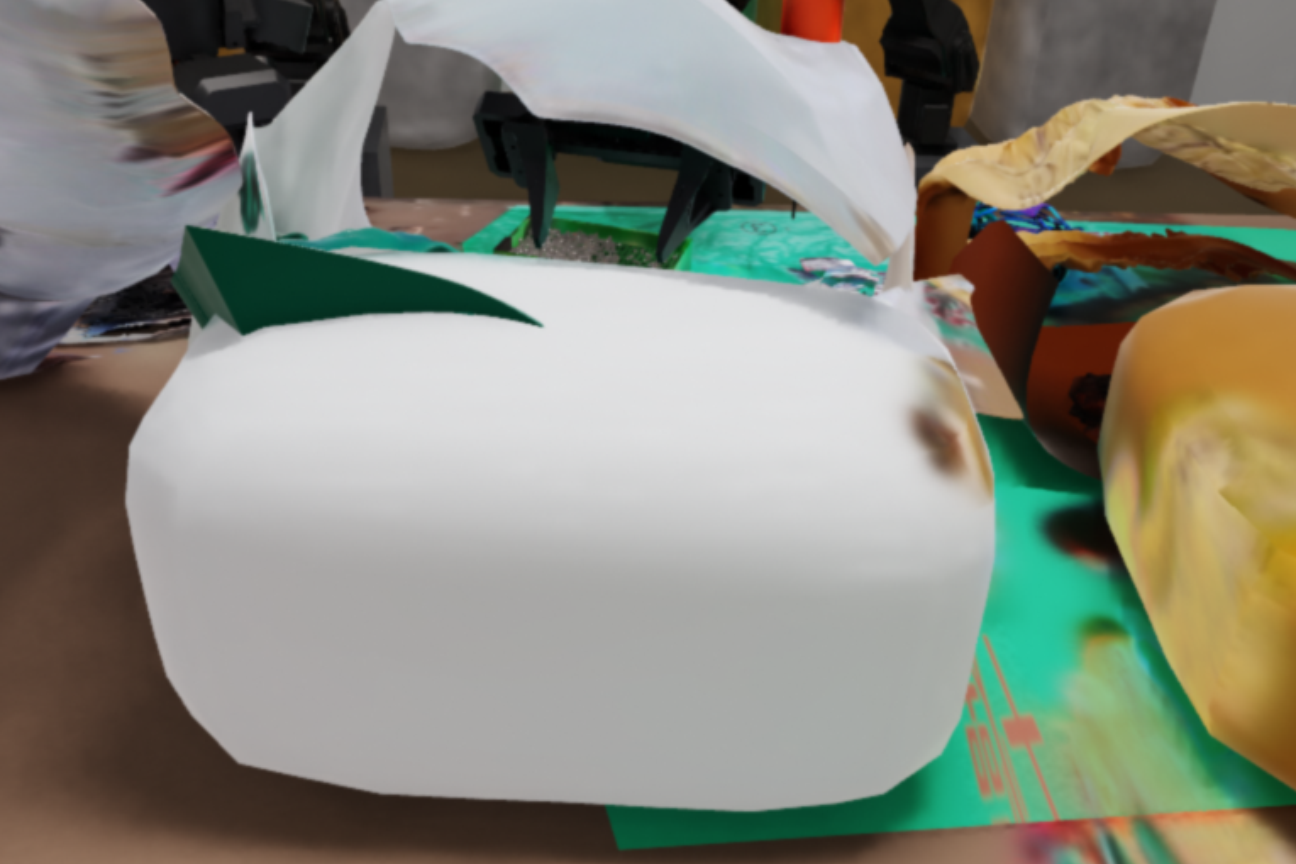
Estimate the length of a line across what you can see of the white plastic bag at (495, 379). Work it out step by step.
Physical size ≈ 36.1 cm
Endpoints: (179, 364), (1017, 404)
Size in pixels = sqrt((1017 - 179)^2 + (404 - 364)^2) = 839 px
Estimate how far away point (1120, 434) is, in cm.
69.2
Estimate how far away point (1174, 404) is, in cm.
63.2
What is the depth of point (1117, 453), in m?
0.697
